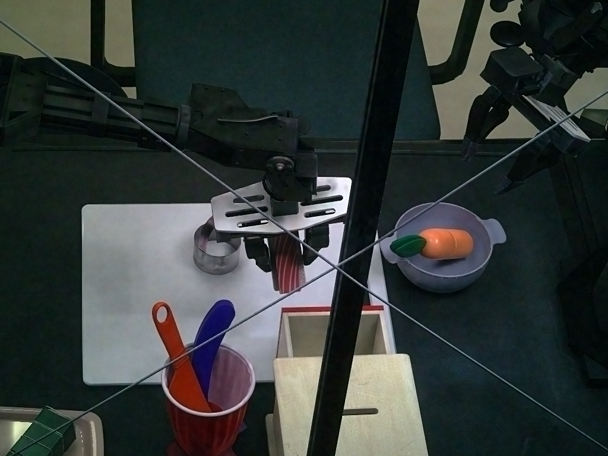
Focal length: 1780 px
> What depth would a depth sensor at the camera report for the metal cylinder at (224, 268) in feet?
6.9
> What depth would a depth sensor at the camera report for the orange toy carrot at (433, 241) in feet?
6.9
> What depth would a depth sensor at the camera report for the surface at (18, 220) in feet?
7.1
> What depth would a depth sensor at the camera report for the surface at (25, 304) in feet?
6.8
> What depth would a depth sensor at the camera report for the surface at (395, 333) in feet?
6.8
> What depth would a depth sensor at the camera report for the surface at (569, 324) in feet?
6.8
